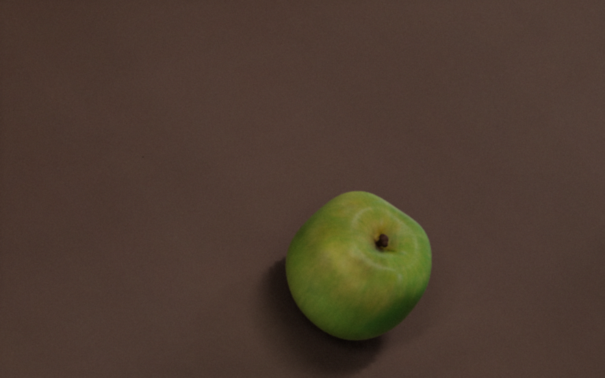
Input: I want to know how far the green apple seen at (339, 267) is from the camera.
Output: 945mm.
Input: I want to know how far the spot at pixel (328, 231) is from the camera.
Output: 955mm.
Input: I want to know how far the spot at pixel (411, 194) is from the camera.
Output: 1105mm.
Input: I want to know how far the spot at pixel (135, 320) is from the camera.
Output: 925mm.
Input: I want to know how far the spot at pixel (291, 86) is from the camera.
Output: 1113mm.
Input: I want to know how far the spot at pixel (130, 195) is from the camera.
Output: 981mm.
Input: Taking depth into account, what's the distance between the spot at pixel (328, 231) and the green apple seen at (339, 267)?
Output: 23mm.
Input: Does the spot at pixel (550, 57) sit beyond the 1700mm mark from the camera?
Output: Nope.
